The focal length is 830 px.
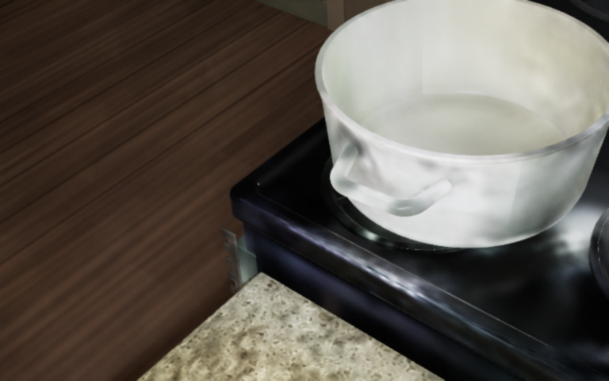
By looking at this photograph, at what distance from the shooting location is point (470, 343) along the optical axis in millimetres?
635

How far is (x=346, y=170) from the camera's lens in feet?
2.02

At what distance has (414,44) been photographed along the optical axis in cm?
78.3

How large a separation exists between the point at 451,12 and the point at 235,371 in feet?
1.25

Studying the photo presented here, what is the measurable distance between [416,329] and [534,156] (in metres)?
0.18

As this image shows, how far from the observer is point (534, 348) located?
0.60 metres

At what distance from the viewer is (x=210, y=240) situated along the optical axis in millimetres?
2029

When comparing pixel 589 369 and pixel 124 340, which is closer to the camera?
pixel 589 369

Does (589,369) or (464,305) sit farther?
(464,305)

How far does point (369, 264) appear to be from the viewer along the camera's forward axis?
0.67 metres

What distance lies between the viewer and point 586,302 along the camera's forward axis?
63.9 centimetres

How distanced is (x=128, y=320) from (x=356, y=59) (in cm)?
125.0

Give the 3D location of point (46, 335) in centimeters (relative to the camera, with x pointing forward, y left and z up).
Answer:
(182.9, 56.9, -31.9)

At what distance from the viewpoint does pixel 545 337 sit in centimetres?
61.5

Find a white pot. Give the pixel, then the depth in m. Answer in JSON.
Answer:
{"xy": [502, 113], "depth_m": 0.795}

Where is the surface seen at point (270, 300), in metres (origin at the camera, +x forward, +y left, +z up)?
(0.721, 0.029, -0.095)

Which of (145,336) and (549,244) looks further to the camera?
(145,336)

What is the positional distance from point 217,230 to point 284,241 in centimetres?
134.0
